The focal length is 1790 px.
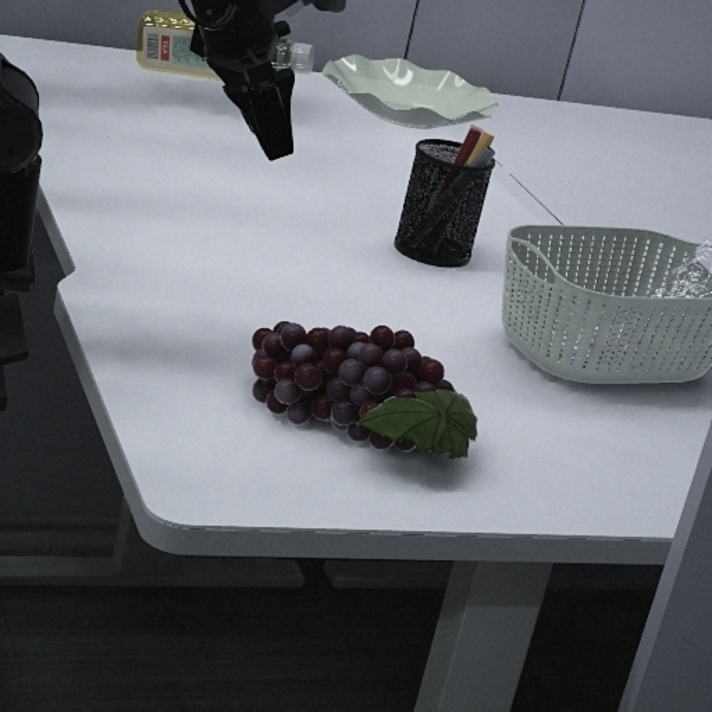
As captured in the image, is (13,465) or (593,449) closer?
(593,449)

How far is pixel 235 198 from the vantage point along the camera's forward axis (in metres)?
1.881

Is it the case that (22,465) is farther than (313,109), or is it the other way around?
(22,465)

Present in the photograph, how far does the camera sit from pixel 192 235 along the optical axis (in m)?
1.754

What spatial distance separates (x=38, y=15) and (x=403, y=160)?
0.534 metres

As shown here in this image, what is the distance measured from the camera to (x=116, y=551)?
2.541 meters

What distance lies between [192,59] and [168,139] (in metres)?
0.176

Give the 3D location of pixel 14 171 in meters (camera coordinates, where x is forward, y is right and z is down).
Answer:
(1.392, -0.266, -0.143)

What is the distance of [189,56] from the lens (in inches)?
84.56

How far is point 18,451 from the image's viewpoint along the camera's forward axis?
2.566 metres

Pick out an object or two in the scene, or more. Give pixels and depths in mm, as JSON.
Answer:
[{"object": "red glitter glue tube", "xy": [460, 160], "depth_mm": 1831}, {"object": "yellow bottle", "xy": [174, 29], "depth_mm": 2139}, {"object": "pale green wavy plate", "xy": [441, 92], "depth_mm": 2358}, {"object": "black mesh pen holder", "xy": [435, 228], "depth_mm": 1803}, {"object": "pale green basket", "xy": [693, 345], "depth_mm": 1627}]

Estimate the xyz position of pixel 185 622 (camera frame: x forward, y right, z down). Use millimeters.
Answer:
(2494, -237, 371)

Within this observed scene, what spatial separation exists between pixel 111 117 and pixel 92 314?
56.8 cm

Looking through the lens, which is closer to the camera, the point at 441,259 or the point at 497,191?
the point at 441,259

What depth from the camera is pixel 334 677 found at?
2446 mm

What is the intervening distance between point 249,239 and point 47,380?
83.5 centimetres

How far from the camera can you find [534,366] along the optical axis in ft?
5.357

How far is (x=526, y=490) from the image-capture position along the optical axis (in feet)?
4.591
